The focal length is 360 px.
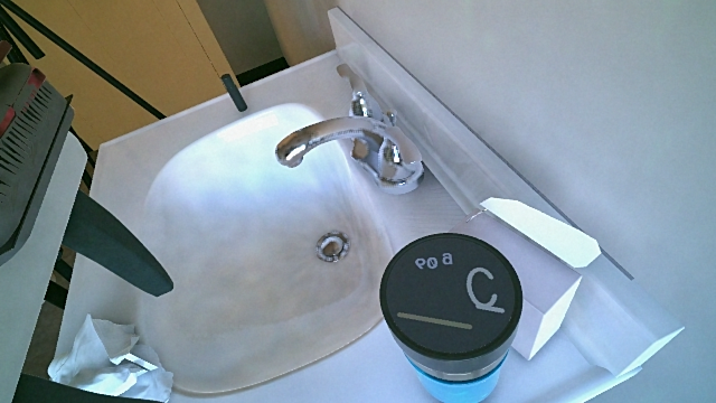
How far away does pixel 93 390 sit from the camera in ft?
1.01

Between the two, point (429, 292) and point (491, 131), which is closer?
point (429, 292)

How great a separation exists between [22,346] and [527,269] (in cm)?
26.3

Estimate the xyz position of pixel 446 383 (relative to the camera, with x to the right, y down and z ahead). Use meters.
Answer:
(0.053, 0.107, 0.215)

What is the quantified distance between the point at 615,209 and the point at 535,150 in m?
0.07

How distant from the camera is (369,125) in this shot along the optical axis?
1.374 ft

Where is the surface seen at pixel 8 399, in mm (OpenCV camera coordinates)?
(-132, 75, 137)

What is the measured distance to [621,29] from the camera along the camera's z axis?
0.577 ft

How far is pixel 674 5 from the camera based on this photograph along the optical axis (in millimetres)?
151

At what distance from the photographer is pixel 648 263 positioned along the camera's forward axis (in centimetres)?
21.8

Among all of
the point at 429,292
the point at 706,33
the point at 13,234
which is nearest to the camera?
the point at 13,234

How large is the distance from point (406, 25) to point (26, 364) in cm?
173.4

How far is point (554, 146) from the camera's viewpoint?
25.4cm

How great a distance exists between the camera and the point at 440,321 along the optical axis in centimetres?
18.9

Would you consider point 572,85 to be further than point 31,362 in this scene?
No

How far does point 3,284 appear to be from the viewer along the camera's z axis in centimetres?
15.2

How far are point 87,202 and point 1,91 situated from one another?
11.0cm
